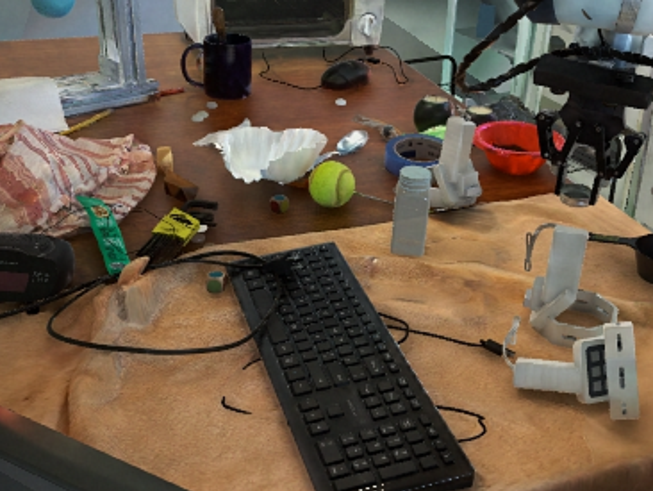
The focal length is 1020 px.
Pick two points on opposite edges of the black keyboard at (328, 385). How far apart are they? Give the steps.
Real size ~ 14.1 cm
Opposite edges: (280, 406), (404, 355)
Size in the image = sqrt((404 - 280)**2 + (406 - 355)**2) = 134 px
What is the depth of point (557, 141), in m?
1.578
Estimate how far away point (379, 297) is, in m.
1.198
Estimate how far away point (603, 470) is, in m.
0.949
